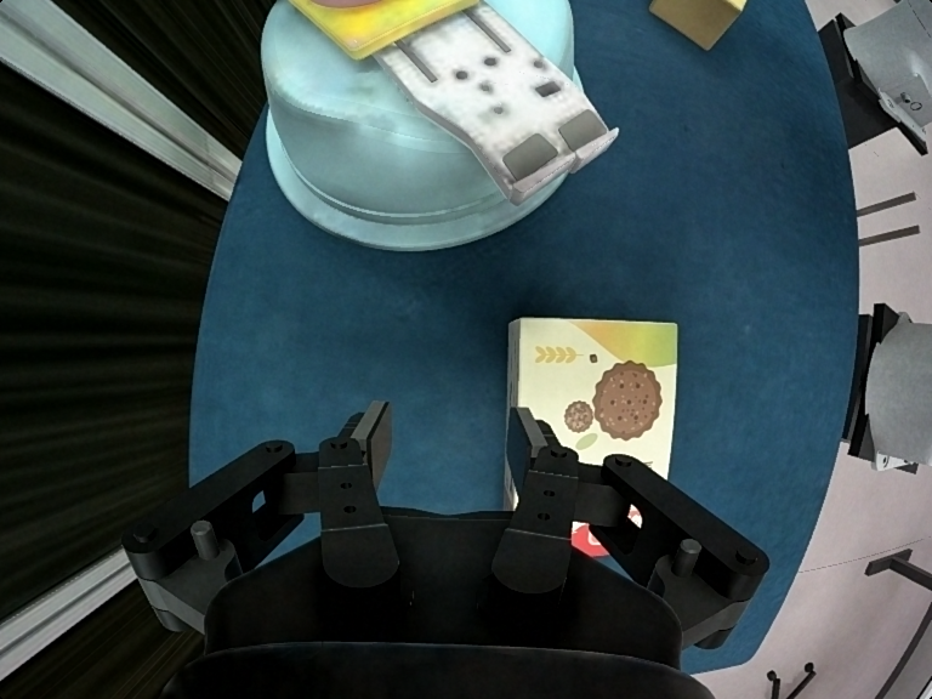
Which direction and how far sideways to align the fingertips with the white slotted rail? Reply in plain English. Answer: Best guess: 0.9 cm right.
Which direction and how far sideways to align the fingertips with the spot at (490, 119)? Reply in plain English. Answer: Best guess: 1.7 cm right.
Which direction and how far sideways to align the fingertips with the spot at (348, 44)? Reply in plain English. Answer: Best guess: 4.5 cm left.
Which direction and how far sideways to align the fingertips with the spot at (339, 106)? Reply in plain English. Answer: Best guess: 5.5 cm left.
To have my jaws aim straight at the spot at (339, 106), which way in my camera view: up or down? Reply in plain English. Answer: Go up to aim at the spot at (339, 106).
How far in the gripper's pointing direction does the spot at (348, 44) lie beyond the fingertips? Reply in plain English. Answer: That'd be 2.2 cm.
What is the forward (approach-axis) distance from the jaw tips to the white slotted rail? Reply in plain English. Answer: 3.2 cm ahead.
